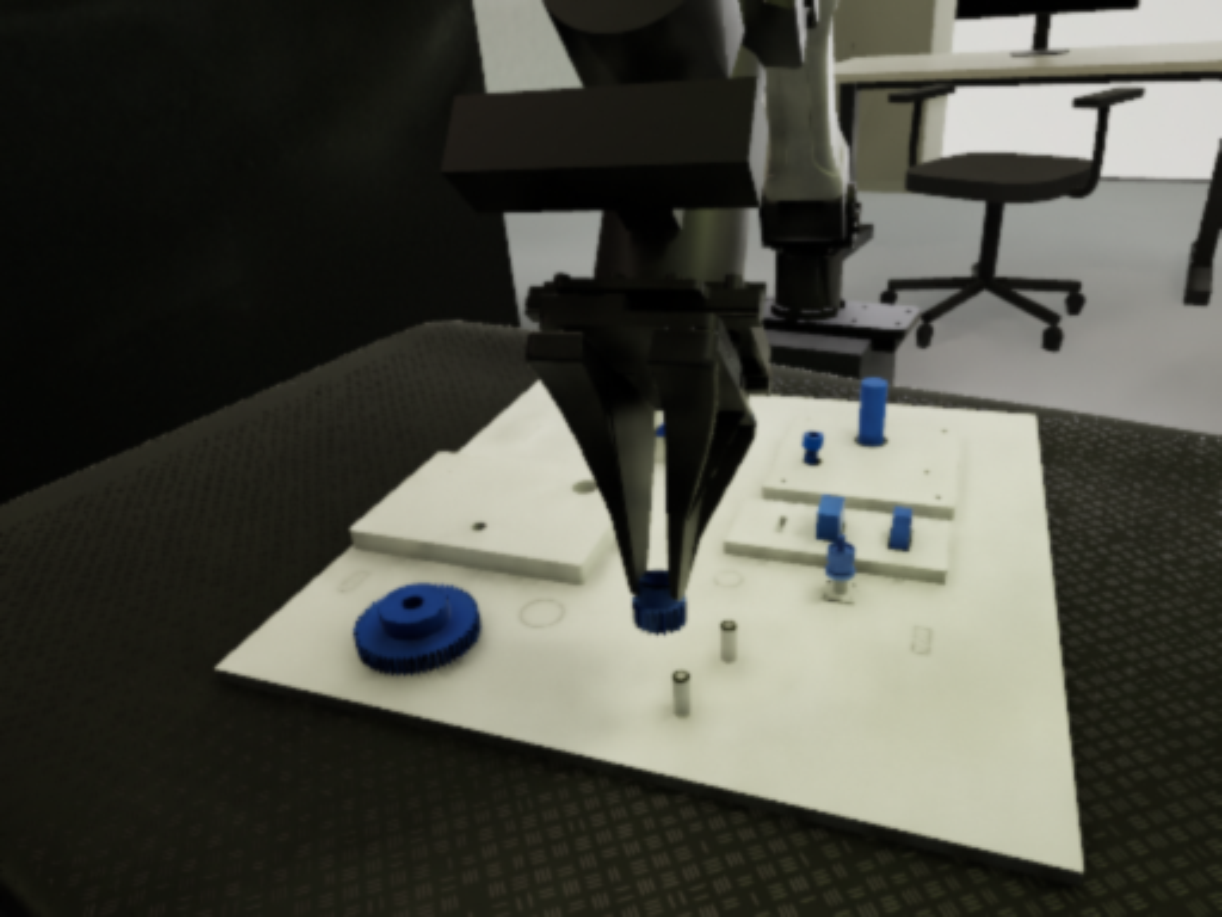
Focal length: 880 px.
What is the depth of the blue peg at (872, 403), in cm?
57.4
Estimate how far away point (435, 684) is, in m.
0.41
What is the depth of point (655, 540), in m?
0.51
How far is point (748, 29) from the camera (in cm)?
34.4
